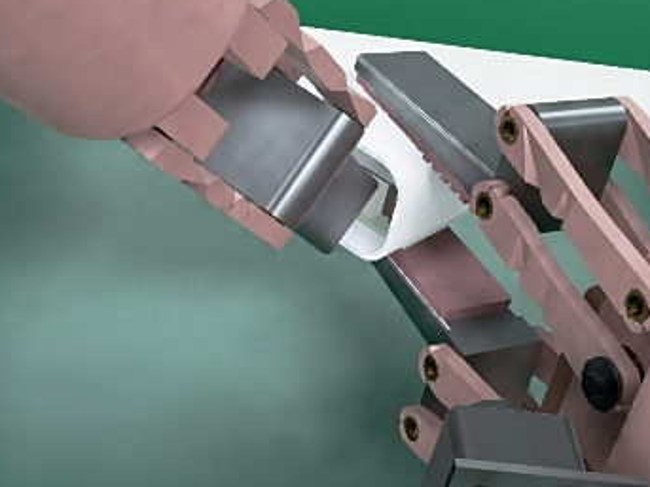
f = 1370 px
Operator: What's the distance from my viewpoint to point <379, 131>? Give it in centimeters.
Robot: 31.2 centimeters
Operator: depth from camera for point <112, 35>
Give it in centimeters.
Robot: 17.2 centimeters
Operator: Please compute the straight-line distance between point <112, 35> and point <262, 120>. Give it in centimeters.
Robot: 7.9 centimeters
